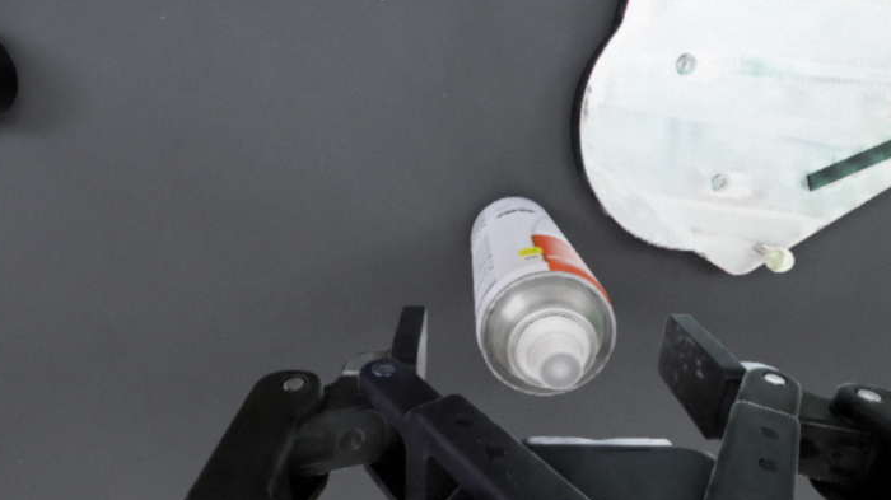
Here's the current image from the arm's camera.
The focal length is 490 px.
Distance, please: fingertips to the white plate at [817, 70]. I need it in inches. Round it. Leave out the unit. 9
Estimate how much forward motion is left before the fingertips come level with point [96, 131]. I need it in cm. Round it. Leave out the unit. 15
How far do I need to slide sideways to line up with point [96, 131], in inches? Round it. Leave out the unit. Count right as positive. -9
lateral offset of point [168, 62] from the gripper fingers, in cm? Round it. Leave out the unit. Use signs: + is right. -19
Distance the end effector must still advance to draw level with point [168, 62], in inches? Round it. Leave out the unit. 6
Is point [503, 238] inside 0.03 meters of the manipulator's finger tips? no
